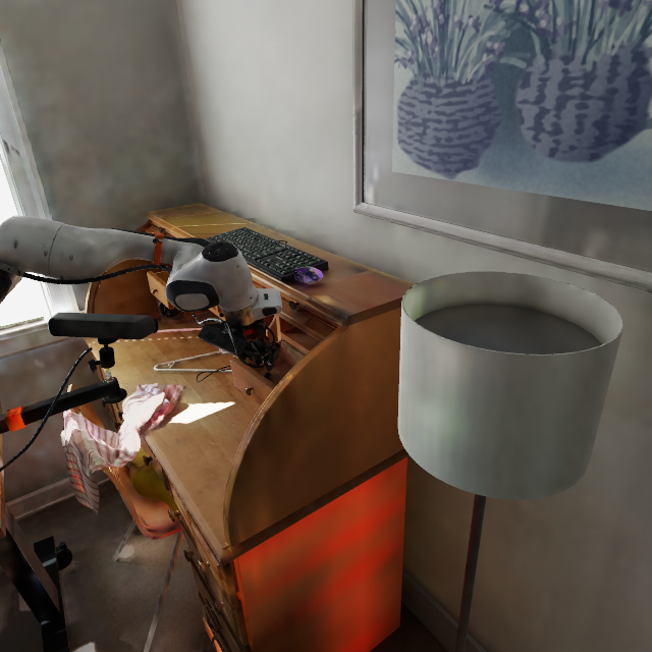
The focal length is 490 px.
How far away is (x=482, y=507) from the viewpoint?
868 millimetres

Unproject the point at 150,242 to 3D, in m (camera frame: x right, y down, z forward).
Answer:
(-0.375, -0.177, 1.045)

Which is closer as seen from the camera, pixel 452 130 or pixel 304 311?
pixel 452 130

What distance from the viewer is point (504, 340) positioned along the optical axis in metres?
0.730

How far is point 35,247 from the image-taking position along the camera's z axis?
2.989 feet

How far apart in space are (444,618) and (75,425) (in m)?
1.189

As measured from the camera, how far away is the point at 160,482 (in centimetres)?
150.8

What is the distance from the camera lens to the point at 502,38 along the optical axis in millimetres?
801

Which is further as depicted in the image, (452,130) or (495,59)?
(452,130)

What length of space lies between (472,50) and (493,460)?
0.690 metres

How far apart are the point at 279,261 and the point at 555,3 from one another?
2.433 feet

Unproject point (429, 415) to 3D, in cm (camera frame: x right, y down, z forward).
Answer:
(14.4, 12.4, 68.1)

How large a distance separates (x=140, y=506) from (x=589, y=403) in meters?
1.334

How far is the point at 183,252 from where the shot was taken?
41.31 inches

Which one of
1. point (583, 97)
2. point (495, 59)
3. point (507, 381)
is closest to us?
point (507, 381)

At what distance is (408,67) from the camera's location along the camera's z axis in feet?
3.198

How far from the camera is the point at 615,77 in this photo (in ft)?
2.251
